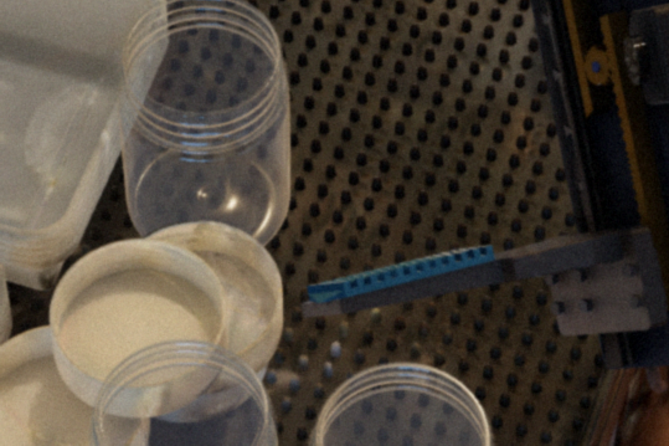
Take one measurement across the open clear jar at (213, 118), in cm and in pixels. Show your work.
Physical size ~ 6.1 cm
Endpoints: (119, 118), (289, 118)
Apparent size = 289 - 119 = 170 px
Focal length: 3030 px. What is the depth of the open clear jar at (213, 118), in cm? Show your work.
Depth = focal length * physical size / apparent size = 3030 * 6.1 / 170 = 108.7 cm
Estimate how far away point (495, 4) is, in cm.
120.7
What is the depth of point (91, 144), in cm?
113.3
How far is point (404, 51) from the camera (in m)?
1.190
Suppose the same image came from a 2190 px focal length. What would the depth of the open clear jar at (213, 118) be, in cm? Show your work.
Depth = focal length * physical size / apparent size = 2190 * 6.1 / 170 = 78.6 cm
